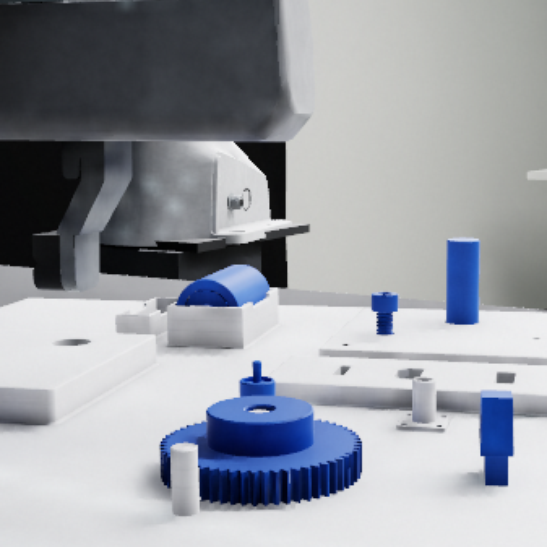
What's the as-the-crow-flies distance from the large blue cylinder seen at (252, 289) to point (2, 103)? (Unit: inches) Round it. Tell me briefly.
I'd say 10 inches.

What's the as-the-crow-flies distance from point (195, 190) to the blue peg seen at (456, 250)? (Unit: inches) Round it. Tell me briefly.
I'd say 21 inches.

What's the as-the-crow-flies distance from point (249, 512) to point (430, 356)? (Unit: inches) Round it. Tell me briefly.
I'd say 7 inches.

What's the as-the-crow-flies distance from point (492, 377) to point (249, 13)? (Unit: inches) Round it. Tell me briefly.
I'd say 7 inches.

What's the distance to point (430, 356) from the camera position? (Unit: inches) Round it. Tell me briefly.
Approximately 19 inches.

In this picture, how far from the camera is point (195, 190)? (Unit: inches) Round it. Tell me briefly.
Estimated at 41 inches.

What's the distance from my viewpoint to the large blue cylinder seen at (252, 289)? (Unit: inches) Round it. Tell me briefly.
About 22 inches from the camera.

